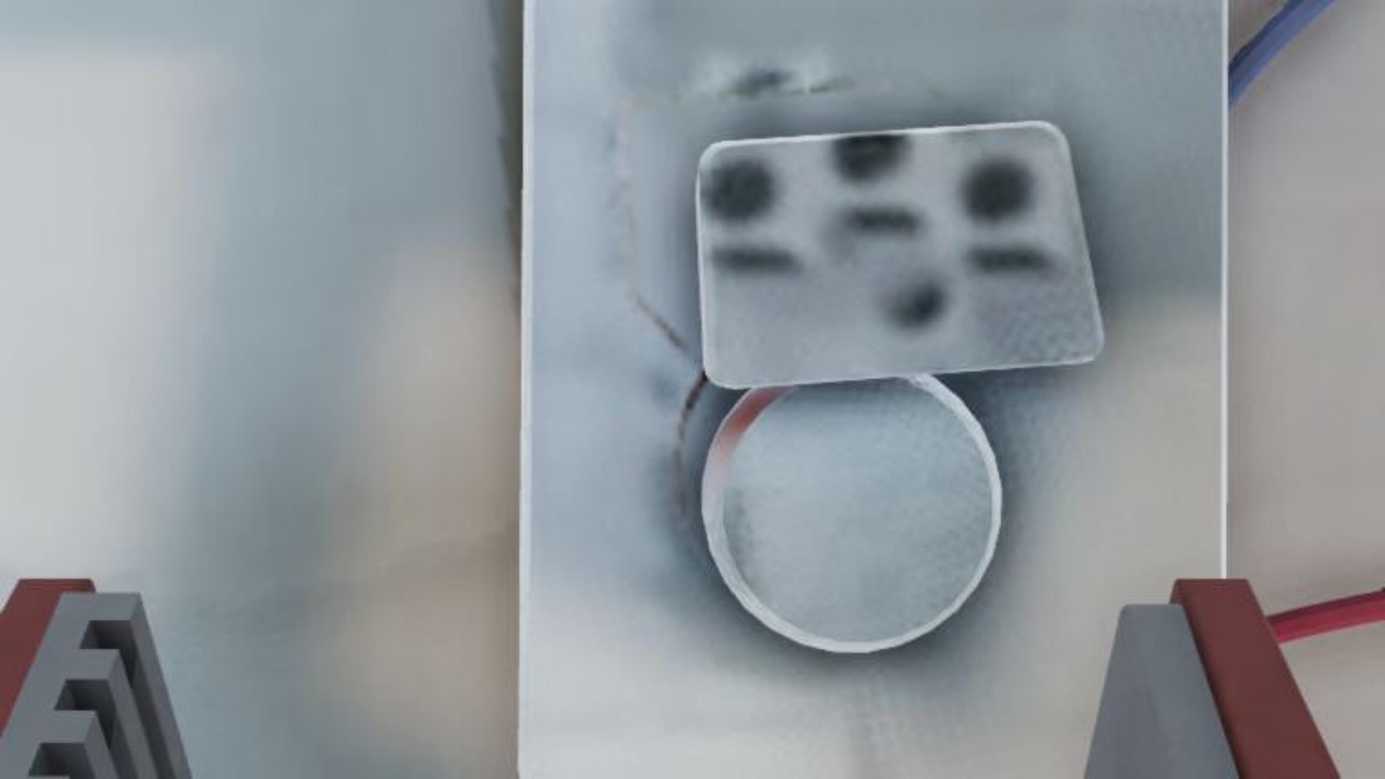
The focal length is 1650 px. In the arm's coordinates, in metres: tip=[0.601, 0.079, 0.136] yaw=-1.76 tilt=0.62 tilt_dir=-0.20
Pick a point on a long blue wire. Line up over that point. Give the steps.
Long blue wire: at (1268, 47)
Spot straight below the gripper: (650, 573)
Gap right in the picture ≈ 0.064 m
Gap up in the picture ≈ 0.051 m
Picture right, in the arm's axes = (cos(yaw), sin(yaw)) = (cos(-1.76), sin(-1.76)) = (-0.188, -0.982)
Picture up, in the arm's axes = (-sin(yaw), cos(yaw)) = (0.982, -0.188)
Move = gap right × picture right + gap up × picture up = 0.064 × (-0.188, -0.982) + 0.051 × (0.982, -0.188) = (0.038, -0.072) m
Goal = tip + move = (0.601, 0.079) + (0.038, -0.072) = (0.639, 0.007) m
Length of the move = √(0.038² + (-0.072)²) = 0.081 m
Lined up to begin with (within 0.02 m)? 0.081 ≥ 0.02, so no
